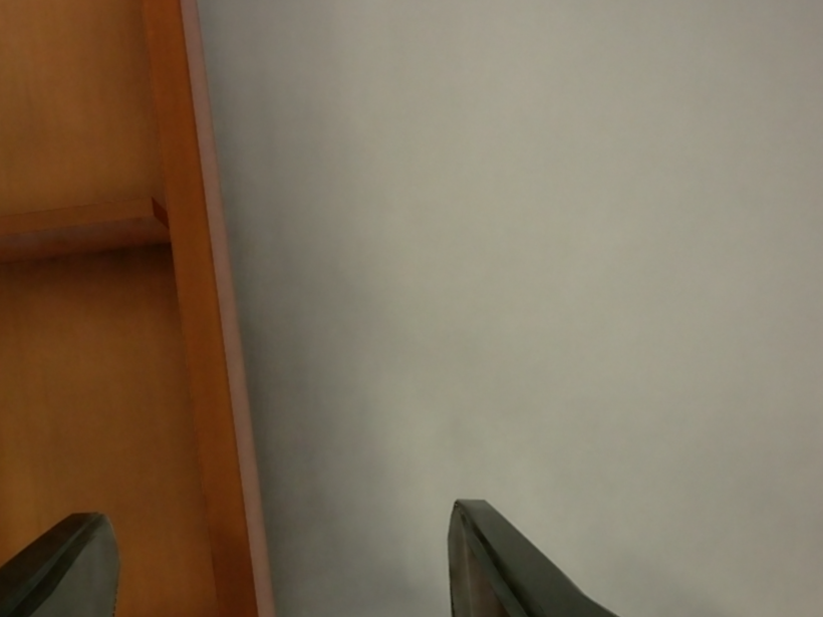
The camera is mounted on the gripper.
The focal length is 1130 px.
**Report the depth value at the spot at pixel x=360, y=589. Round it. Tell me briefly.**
0.24 metres, roughly.

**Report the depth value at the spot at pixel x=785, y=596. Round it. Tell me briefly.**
0.24 metres, roughly.

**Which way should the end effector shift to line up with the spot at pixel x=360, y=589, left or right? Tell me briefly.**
My answer: right.

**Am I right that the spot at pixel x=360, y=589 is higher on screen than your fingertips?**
No.

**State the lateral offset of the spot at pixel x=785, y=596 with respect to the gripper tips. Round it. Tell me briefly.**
Maybe 0.10 metres to the right.

